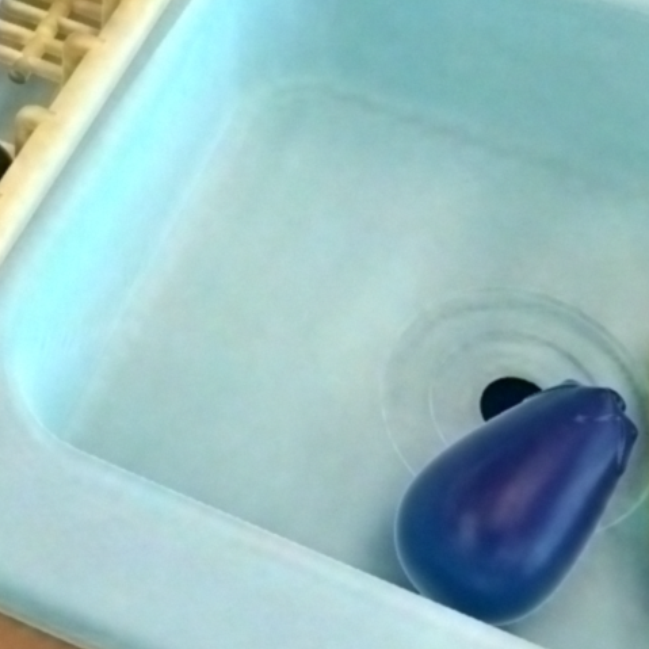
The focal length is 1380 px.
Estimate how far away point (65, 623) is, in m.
0.24
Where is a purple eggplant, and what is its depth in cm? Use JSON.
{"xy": [464, 511], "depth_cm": 27.5}
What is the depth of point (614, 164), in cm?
37.0
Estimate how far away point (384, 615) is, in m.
0.24
